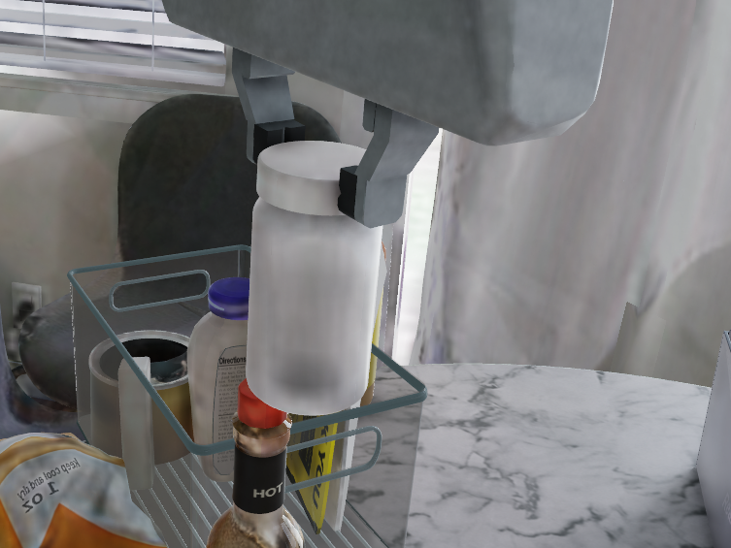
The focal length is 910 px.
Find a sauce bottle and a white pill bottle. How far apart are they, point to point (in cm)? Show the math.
Sauce bottle: pixel (254, 543), depth ≈ 42.5 cm
White pill bottle: pixel (286, 353), depth ≈ 33.4 cm
Gap across the image ≈ 10.8 cm
Depth gap = 42.5 - 33.4 = 9.1 cm
Straight-line distance = sqrt(gap across the image^2 + depth gap^2) = sqrt(10.8^2 + 9.1^2) = 14.1 cm
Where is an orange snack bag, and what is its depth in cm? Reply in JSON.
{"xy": [52, 547], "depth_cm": 50.0}
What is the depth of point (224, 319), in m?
0.60
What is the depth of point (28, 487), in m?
0.51
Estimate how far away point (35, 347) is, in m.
1.33
